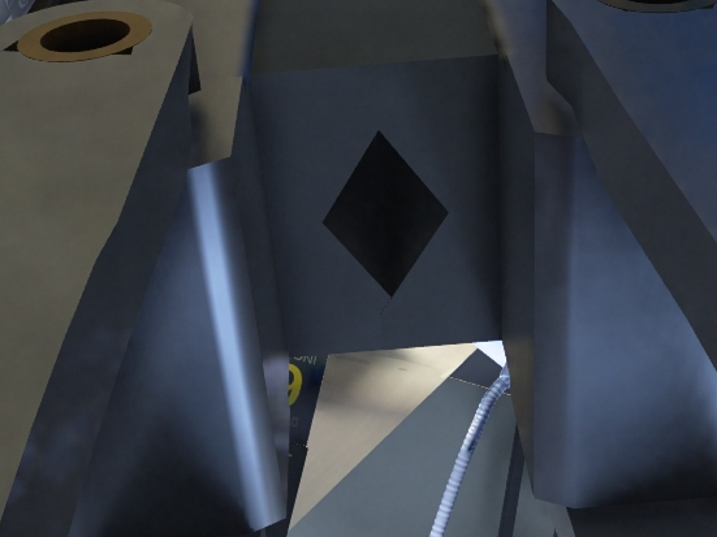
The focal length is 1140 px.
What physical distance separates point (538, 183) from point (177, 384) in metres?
0.020

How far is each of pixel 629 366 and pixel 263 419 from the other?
1.8 centimetres

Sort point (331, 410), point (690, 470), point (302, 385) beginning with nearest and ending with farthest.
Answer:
point (690, 470) → point (302, 385) → point (331, 410)

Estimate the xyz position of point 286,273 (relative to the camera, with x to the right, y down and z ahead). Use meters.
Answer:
(-0.004, 0.000, 0.068)

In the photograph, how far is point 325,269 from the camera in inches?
2.69

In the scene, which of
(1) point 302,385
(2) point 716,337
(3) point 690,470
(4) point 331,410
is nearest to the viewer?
(2) point 716,337

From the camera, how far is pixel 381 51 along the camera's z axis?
2.47 inches

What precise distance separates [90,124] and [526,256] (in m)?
0.023

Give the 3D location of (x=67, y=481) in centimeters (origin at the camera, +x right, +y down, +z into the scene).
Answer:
(-0.8, 0.6, 3.1)

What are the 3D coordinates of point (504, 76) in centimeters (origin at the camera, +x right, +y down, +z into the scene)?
(0.8, -1.0, 5.9)

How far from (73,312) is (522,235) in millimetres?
30

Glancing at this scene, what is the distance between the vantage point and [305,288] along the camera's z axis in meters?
0.069

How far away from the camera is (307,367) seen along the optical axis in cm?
72.0

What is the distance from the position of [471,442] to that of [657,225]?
656 mm

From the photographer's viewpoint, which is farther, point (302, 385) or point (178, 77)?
point (302, 385)

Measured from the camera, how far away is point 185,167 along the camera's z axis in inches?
1.86

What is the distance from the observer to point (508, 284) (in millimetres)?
65

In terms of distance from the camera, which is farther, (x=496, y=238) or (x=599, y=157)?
(x=496, y=238)

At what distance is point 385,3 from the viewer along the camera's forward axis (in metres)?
0.069

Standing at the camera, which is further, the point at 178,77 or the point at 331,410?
the point at 331,410

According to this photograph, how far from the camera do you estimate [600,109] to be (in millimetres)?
44

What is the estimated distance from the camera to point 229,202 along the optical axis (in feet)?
0.168

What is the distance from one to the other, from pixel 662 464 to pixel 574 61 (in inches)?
0.91
